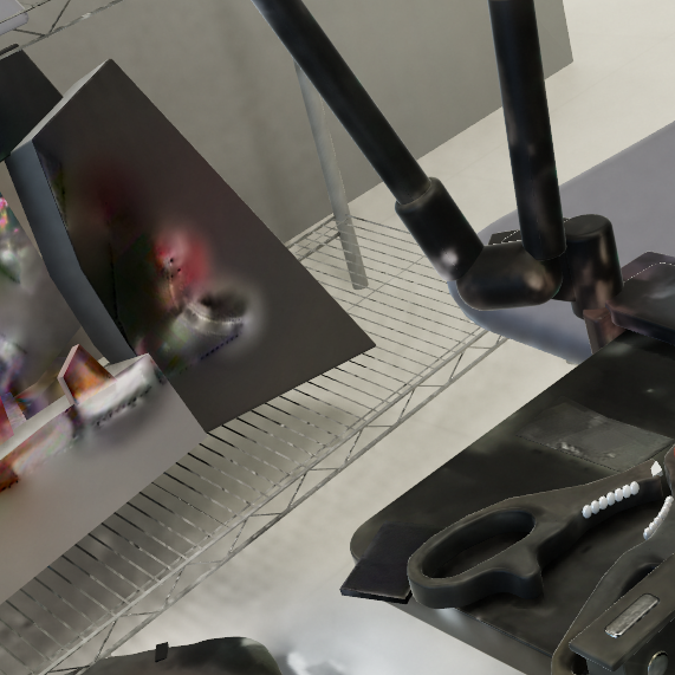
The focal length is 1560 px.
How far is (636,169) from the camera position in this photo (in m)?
1.400

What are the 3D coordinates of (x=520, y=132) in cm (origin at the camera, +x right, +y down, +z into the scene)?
(7.2, -8.0, 61.1)

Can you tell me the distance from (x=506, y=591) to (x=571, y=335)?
705 millimetres

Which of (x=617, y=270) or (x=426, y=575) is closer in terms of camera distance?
(x=426, y=575)

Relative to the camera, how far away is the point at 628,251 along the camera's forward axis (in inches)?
49.71

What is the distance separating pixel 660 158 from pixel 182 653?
2.104 feet

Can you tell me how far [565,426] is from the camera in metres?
0.595

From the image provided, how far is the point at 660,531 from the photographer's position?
0.507 m

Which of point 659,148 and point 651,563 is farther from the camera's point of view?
point 659,148

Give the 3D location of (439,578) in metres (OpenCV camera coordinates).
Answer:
(0.033, 0.079, 0.513)

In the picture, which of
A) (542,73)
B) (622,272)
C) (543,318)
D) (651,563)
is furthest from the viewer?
(543,318)

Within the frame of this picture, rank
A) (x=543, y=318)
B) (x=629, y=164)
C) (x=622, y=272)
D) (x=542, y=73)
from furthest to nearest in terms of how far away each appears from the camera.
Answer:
(x=629, y=164)
(x=543, y=318)
(x=622, y=272)
(x=542, y=73)

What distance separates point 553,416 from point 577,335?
0.603 metres

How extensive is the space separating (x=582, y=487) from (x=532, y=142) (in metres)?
0.149

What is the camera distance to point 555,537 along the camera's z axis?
519 millimetres

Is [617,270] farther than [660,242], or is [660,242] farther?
[660,242]

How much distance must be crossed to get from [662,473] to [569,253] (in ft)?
0.434

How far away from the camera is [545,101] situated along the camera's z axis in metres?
0.609

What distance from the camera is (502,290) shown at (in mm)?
640

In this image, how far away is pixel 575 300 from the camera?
65.0cm

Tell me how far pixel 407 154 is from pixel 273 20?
0.078 meters

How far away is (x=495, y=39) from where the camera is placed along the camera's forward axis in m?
0.599

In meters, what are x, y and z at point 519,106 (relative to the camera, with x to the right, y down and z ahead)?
(0.071, -0.089, 0.606)
